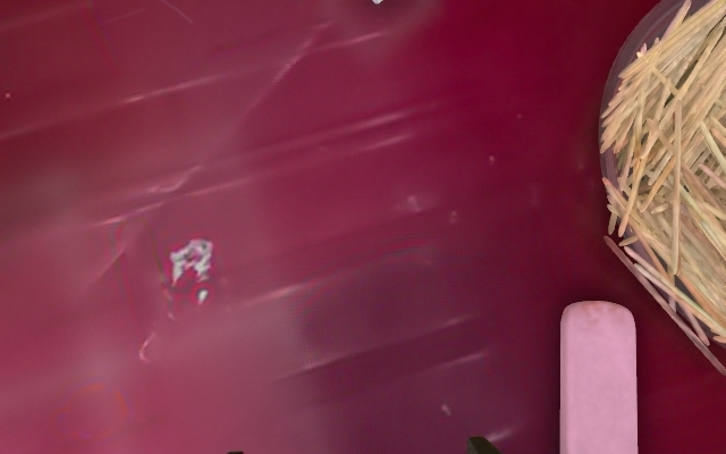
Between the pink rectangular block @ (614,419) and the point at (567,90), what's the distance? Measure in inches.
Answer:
about 4.6 inches
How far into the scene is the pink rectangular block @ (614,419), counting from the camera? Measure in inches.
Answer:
about 7.0 inches
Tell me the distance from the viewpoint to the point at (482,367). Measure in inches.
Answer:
about 7.4 inches
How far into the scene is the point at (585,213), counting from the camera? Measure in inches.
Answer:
about 7.7 inches
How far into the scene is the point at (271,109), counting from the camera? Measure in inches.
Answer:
about 7.9 inches
